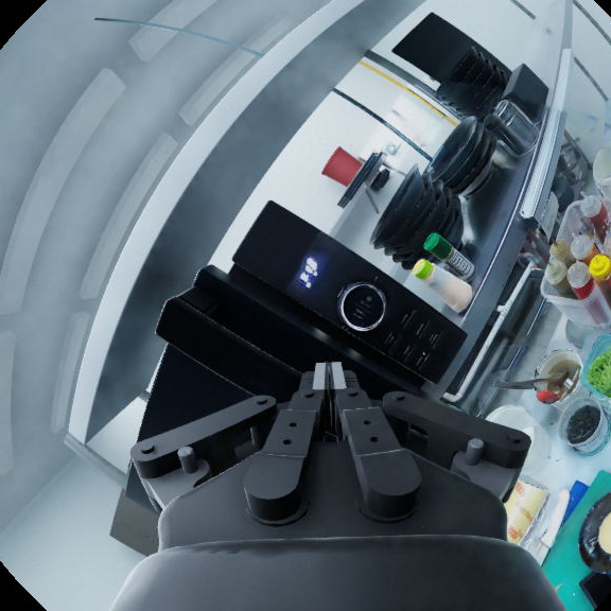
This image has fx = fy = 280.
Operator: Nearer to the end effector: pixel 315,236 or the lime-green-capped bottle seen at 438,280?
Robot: pixel 315,236
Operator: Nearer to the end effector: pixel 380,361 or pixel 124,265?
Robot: pixel 380,361
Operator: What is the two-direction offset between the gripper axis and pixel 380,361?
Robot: 6.0 cm to the right and 4.4 cm down
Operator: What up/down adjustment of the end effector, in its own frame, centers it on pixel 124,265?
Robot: 6.9 cm up
